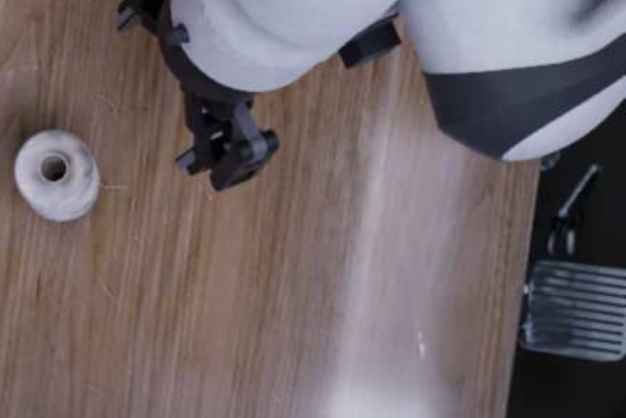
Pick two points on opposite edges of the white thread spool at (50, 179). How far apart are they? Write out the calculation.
True span ≈ 5.2 cm
Opposite edges: (24, 197), (90, 153)
Span in the image = sqrt((90 - 24)^2 + (197 - 153)^2) = 79 px
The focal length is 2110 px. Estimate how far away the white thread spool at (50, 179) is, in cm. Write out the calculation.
Distance = focal length * true span / span in the image = 2110 * 5.2 / 79 = 138.9 cm
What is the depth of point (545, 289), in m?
1.969
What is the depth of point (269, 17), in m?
1.019
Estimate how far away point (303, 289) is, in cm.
146.9
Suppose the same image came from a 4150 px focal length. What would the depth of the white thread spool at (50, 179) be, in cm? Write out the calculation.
Distance = focal length * true span / span in the image = 4150 * 5.2 / 79 = 273.2 cm
